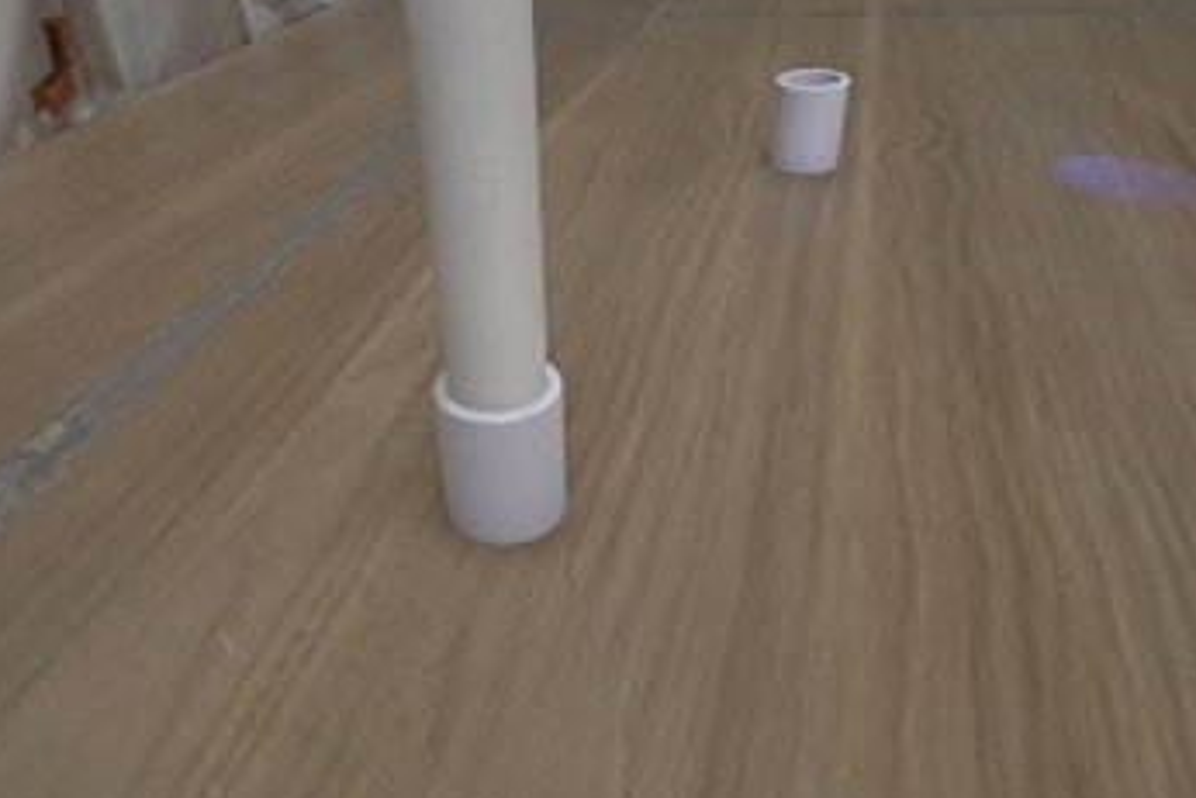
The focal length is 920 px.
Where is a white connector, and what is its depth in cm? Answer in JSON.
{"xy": [803, 108], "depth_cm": 43.3}
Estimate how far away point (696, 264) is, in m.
0.381
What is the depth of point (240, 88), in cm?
68.3
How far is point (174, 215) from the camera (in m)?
0.475
